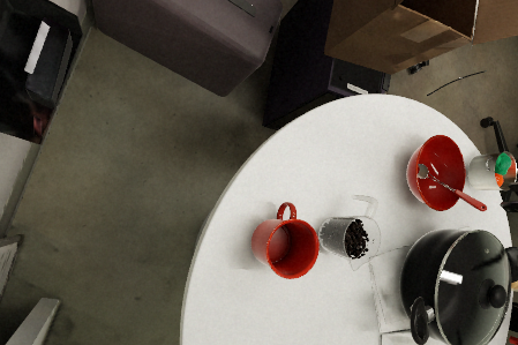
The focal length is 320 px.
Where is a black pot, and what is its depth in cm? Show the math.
Position in the image: (427, 262)
Edges: (419, 344), (439, 229)
Apparent size = sqrt((439 - 419)^2 + (344 - 229)^2) = 117 px
Physical size: about 23.6 cm
Depth = focal length * physical size / apparent size = 320 * 23.6 / 117 = 64.5 cm
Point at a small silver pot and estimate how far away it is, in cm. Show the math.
Position in the image: (481, 165)
Edges: (468, 171), (516, 171)
Apparent size = 516 - 468 = 48 px
Physical size: about 11.5 cm
Depth = focal length * physical size / apparent size = 320 * 11.5 / 48 = 76.7 cm
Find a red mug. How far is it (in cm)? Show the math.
Position in the image: (295, 256)
Edges: (265, 220), (310, 270)
Apparent size = sqrt((310 - 265)^2 + (270 - 220)^2) = 67 px
Physical size: about 10.9 cm
Depth = focal length * physical size / apparent size = 320 * 10.9 / 67 = 52.1 cm
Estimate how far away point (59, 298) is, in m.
0.994
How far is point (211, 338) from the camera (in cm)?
50.3
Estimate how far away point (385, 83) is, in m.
0.953
